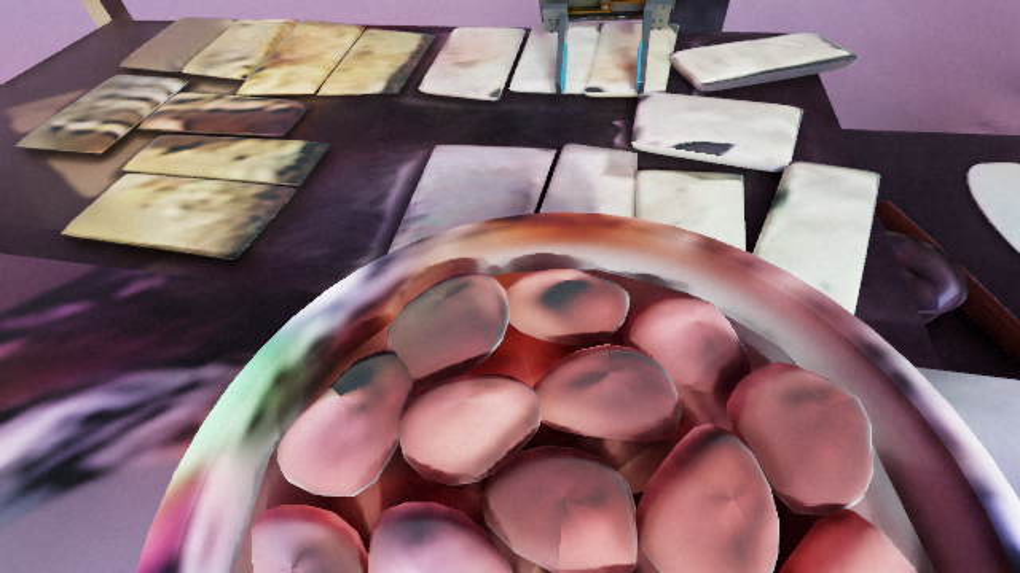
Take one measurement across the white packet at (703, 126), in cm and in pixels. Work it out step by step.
Actual span: about 14.4 cm
Opposite edges: (634, 117), (795, 140)
Span in pixels = sqrt((795 - 634)^2 + (140 - 117)^2) = 163 px
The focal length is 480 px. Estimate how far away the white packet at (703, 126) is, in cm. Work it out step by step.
Depth = focal length * actual span / span in pixels = 480 * 14.4 / 163 = 42.4 cm
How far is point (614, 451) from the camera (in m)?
0.173
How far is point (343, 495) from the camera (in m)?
0.166
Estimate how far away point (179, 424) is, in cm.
25.6
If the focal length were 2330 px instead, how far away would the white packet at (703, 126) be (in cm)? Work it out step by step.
Depth = focal length * actual span / span in pixels = 2330 * 14.4 / 163 = 205.8 cm
